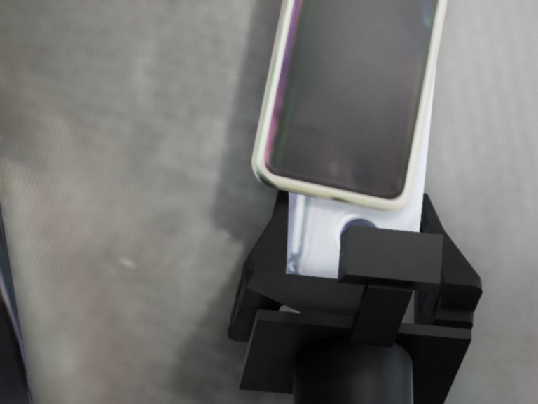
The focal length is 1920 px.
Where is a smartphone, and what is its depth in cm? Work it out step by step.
Position in the image: (356, 130)
Edge pixels: (266, 79), (427, 108)
Apparent span = √((427 − 266)² + (108 − 79)²) = 164 px
Real span ≈ 8.2 cm
Depth = focal length × real span / apparent span = 1920 × 8.2 / 164 = 96.0 cm
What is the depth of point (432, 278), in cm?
84.5
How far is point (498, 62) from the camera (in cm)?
102.4
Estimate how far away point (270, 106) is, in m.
0.95
